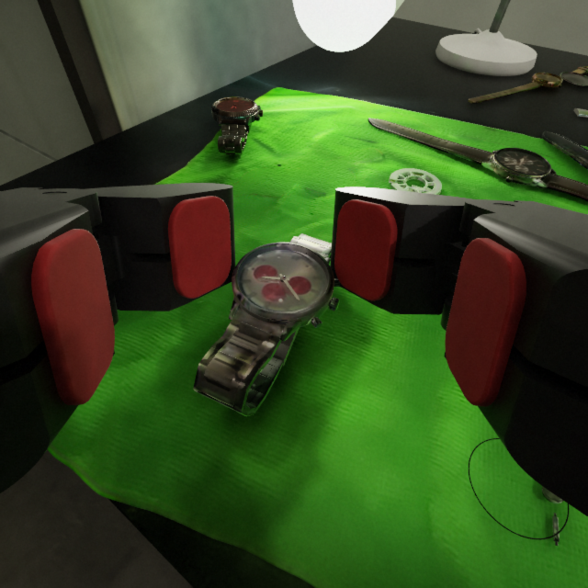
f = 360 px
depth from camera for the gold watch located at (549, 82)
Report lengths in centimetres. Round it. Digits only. 40
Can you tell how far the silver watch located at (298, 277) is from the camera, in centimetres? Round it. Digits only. 15
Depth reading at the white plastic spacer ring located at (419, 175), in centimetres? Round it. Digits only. 27
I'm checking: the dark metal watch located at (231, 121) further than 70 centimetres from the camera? no
